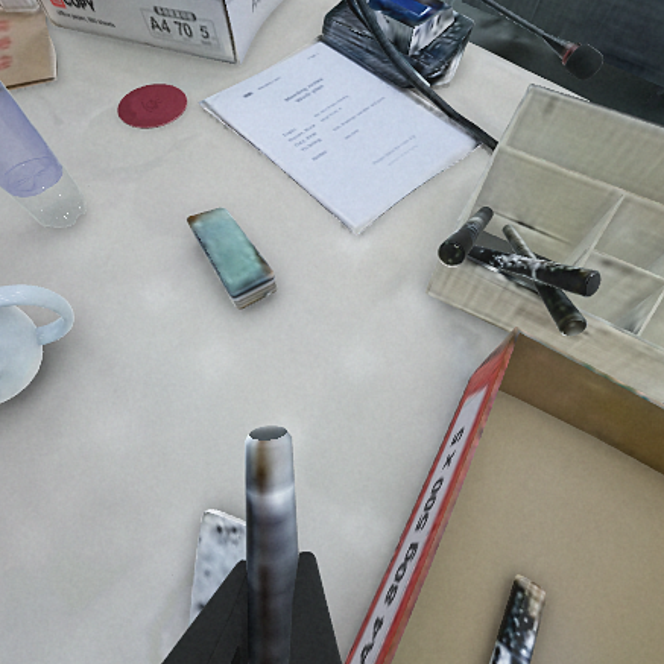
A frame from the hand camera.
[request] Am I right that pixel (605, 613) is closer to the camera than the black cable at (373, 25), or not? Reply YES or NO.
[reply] YES.
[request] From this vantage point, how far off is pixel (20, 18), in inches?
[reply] 22.4 inches.
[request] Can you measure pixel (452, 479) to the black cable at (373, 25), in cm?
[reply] 57.2 centimeters.
